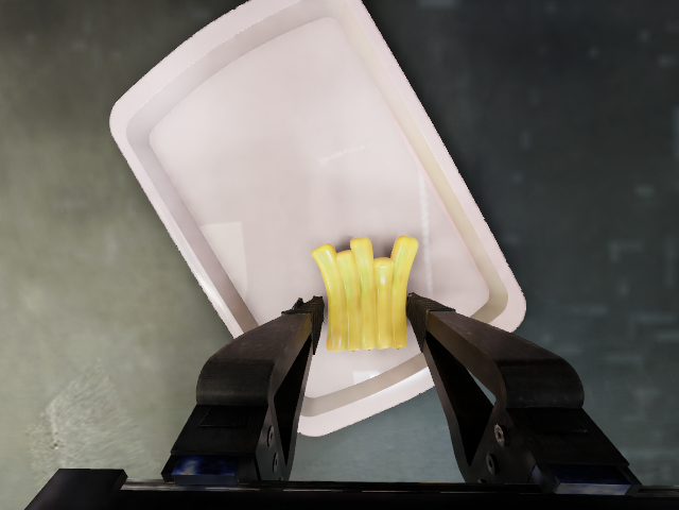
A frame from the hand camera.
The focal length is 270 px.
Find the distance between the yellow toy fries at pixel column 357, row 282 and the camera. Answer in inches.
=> roughly 5.5 inches
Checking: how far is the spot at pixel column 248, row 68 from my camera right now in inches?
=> roughly 5.8 inches
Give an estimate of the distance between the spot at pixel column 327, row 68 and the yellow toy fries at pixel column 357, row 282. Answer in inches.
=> roughly 4.6 inches
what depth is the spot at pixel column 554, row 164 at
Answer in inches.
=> roughly 5.9 inches
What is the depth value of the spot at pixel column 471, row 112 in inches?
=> roughly 5.9 inches
